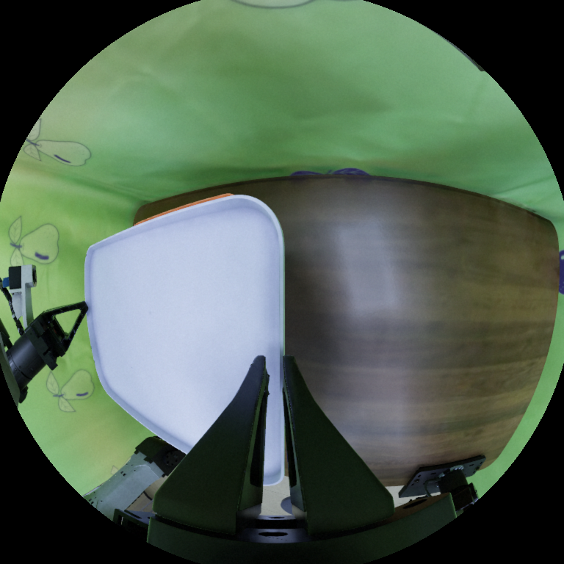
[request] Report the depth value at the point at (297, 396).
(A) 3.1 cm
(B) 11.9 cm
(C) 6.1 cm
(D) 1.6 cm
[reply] (C)
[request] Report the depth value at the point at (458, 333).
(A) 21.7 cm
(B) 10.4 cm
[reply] (A)
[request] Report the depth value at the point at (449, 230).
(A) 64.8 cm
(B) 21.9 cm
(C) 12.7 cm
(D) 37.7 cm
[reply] (B)
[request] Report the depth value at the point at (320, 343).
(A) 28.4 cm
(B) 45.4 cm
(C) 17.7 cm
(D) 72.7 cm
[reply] (A)
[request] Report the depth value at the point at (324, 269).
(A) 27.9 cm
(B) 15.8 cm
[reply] (A)
